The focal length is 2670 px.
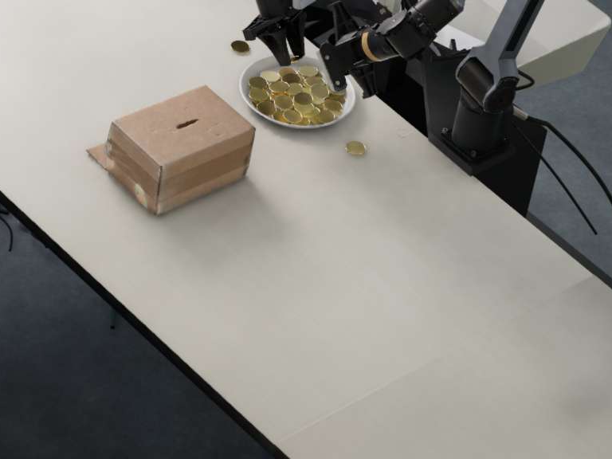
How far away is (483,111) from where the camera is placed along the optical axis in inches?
172.98

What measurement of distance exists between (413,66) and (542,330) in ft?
2.351

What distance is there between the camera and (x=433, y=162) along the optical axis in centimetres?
447.5

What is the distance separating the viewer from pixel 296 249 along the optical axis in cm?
426.5

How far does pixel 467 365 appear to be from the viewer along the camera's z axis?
13.493ft

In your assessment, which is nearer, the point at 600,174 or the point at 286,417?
the point at 286,417

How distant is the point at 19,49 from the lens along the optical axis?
14.949ft

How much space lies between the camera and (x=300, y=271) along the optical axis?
4227 mm

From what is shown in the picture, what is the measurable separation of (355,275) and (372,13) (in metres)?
0.678

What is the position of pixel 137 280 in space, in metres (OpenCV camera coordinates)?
(-0.263, 0.079, 4.161)

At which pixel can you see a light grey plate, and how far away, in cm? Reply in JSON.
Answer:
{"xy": [351, 92], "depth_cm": 456.5}

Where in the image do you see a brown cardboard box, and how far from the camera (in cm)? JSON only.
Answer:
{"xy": [158, 143], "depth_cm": 425.2}

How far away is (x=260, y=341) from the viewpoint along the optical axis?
13.432ft

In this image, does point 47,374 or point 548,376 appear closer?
point 548,376

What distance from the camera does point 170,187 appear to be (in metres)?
4.256

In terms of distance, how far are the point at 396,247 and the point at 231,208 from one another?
0.275 m

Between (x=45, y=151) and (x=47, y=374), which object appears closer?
(x=45, y=151)

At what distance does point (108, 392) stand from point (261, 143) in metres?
0.788

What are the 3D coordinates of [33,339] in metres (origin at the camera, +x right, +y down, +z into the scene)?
(-0.522, 0.210, 5.107)
